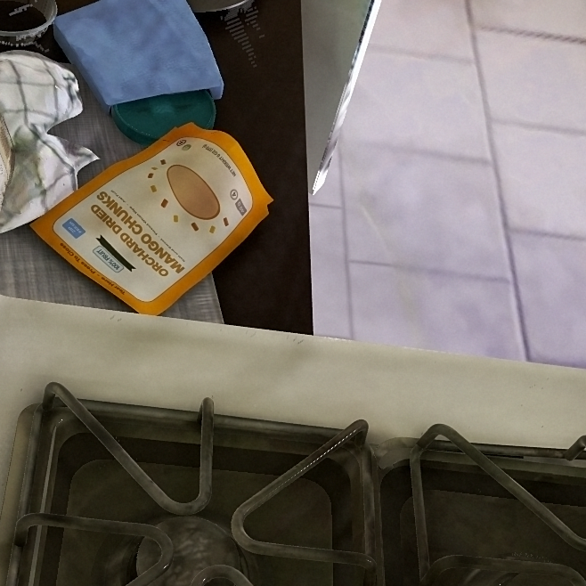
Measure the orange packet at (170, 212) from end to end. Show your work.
Physical span ≈ 18.4 cm
Endpoints: (87, 275), (246, 156)
Span in the image = √((246 - 87)² + (275 - 156)²) = 199 px
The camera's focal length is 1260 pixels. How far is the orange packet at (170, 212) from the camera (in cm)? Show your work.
Depth = focal length × physical span / span in the image = 1260 × 18.4 / 199 = 116.5 cm
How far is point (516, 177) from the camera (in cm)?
240.9
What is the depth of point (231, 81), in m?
1.294
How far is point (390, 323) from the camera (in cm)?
212.0
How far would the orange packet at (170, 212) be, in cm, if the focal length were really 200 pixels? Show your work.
Depth = focal length × physical span / span in the image = 200 × 18.4 / 199 = 18.5 cm
